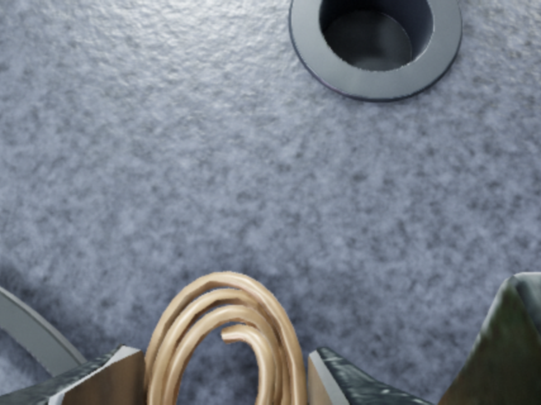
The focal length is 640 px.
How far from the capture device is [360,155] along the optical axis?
0.180 m

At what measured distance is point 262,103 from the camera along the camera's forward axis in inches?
7.22

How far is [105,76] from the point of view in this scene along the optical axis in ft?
0.606

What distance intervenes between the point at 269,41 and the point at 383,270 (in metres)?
0.074

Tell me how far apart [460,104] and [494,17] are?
0.031 metres

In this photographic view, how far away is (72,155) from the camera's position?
0.586 feet

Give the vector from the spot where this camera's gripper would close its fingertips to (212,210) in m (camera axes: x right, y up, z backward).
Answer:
(-0.005, 0.028, -0.037)

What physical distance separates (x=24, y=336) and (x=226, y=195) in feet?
0.205

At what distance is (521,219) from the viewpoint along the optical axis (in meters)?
0.176

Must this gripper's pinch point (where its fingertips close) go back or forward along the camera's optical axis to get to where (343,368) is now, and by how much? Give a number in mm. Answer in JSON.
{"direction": "back", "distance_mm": 26}

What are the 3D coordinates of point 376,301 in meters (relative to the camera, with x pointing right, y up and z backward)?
(0.028, -0.026, -0.170)

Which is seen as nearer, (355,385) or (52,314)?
(355,385)

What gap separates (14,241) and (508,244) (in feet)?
0.438

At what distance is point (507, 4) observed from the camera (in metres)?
0.193

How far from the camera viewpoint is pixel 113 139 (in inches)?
7.08

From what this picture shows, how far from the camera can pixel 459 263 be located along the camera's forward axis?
0.567ft

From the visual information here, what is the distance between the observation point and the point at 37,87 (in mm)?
184

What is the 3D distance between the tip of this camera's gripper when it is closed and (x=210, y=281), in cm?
1.6

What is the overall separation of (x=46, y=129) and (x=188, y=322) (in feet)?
0.250

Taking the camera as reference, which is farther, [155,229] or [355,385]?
[155,229]

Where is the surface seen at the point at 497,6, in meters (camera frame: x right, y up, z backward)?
(0.068, 0.058, -0.193)

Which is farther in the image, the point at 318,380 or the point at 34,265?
the point at 34,265

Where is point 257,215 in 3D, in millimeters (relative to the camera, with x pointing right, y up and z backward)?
(-3, -4, -175)

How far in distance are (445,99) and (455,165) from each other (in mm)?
20

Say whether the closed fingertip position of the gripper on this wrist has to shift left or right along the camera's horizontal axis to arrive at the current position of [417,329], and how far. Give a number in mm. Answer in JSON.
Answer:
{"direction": "right", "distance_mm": 49}
